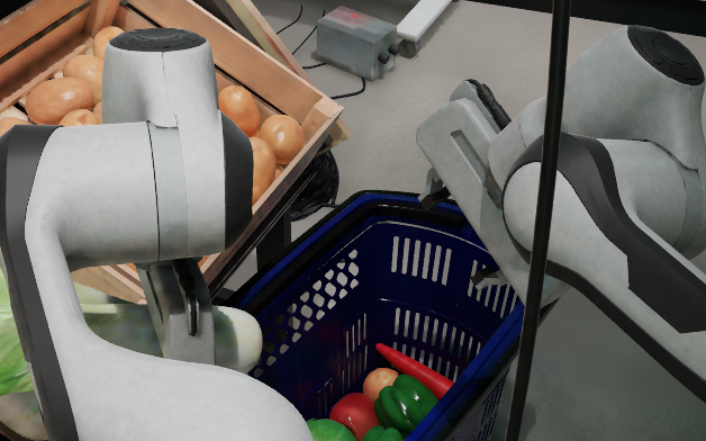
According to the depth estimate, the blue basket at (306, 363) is 4.7 feet from the camera.
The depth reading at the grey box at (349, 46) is 7.8 feet.
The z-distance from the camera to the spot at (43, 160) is 2.1 feet.
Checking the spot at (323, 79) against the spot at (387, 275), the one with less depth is the spot at (387, 275).
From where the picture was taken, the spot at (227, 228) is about 2.2 feet away.
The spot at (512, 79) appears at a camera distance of 7.9 feet.
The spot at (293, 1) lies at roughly 8.9 feet from the camera.
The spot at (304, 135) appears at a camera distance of 4.5 feet.
